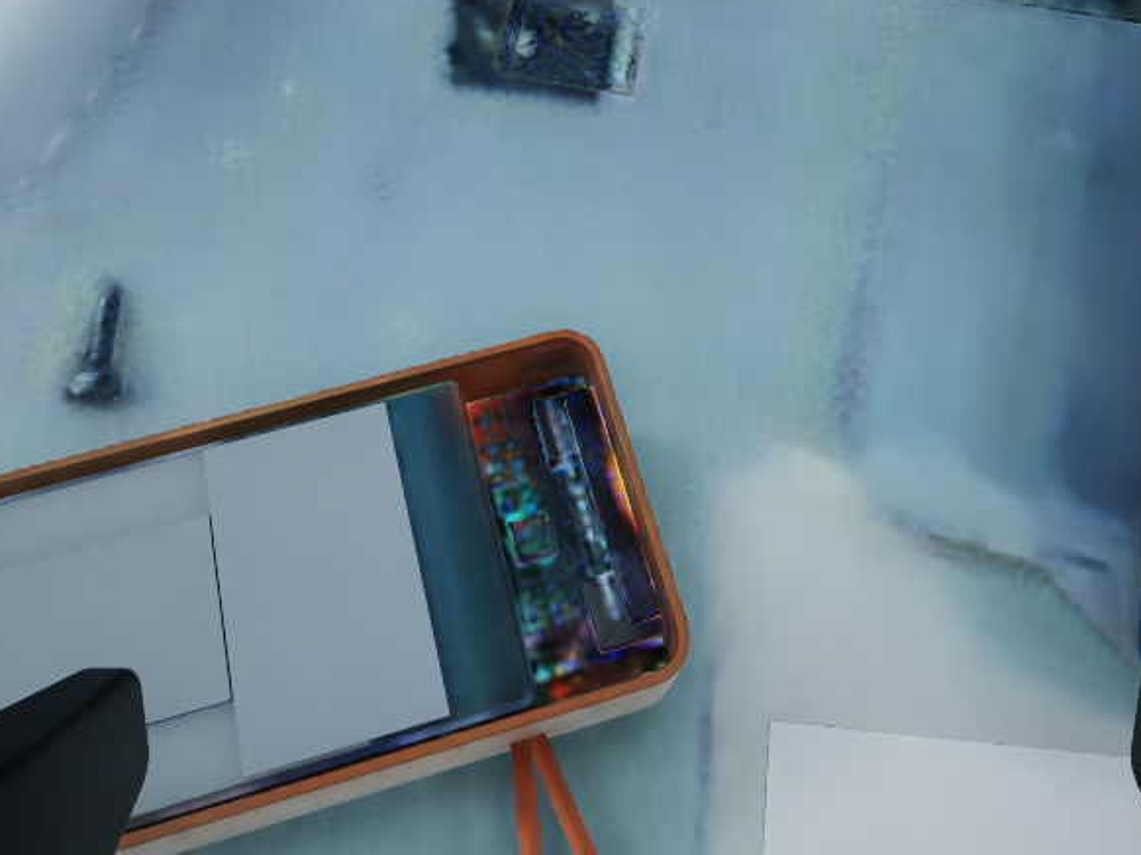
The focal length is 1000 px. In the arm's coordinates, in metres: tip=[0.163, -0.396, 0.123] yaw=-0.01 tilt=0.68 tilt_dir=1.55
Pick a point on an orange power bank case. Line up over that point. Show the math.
Orange power bank case: pixel (483, 430)
Spot straight below the gripper: (616, 766)
Gap right in the picture ≈ -0.026 m
Gap up in the picture ≈ 0.061 m
Picture right, in the arm's axes = (cos(yaw), sin(yaw)) = (cos(-0.01), sin(-0.01)) = (1.000, -0.010)
Picture up, in the arm's axes = (-sin(yaw), cos(yaw)) = (0.010, 1.000)
Move = gap right × picture right + gap up × picture up = -0.026 × (1.000, -0.010) + 0.061 × (0.010, 1.000) = (-0.025, 0.061) m
Goal = tip + move = (0.163, -0.396) + (-0.025, 0.061) = (0.138, -0.335) m
Distance to move = √((-0.025)² + 0.061²) = 0.066 m
Already lined up (within 0.02 m)? 0.066 ≥ 0.02, so no
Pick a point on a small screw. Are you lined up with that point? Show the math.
Small screw: pixel (95, 379)
Spot straight below the gripper: (616, 766)
Gap right in the picture ≈ -0.117 m
Gap up in the picture ≈ 0.081 m
Picture right, in the arm's axes = (cos(yaw), sin(yaw)) = (cos(-0.01), sin(-0.01)) = (1.000, -0.010)
Picture up, in the arm's axes = (-sin(yaw), cos(yaw)) = (0.010, 1.000)
Move = gap right × picture right + gap up × picture up = -0.117 × (1.000, -0.010) + 0.081 × (0.010, 1.000) = (-0.116, 0.082) m
Goal = tip + move = (0.163, -0.396) + (-0.116, 0.082) = (0.047, -0.314) m
Distance to move = √((-0.116)² + 0.082²) = 0.142 m
Lined up (within 0.02 m)? 0.142 ≥ 0.02, so no
